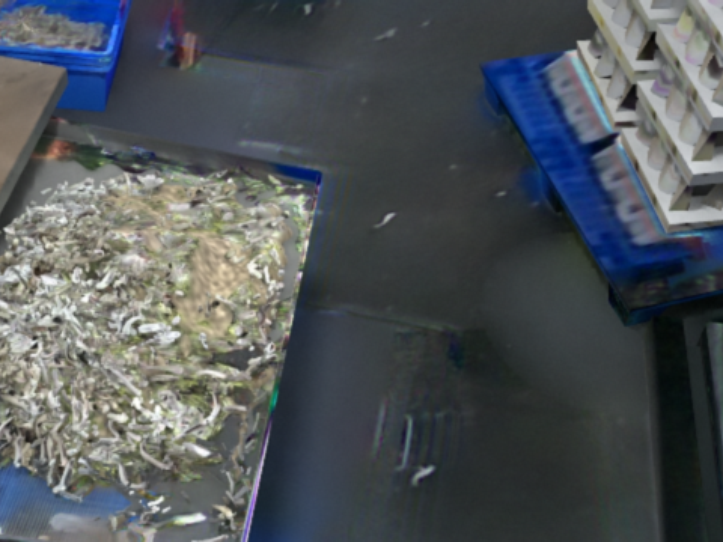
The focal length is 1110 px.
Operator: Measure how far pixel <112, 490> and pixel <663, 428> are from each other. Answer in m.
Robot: 1.41 metres.
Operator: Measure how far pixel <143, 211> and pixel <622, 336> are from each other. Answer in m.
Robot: 1.42 metres.
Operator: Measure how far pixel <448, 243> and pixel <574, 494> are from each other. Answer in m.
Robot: 0.87 metres.
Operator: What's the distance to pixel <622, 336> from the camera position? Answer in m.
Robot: 3.07 metres.
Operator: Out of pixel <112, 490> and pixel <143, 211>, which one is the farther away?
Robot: Pixel <143, 211>.
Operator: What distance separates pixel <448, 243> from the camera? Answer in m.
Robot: 3.26 metres.
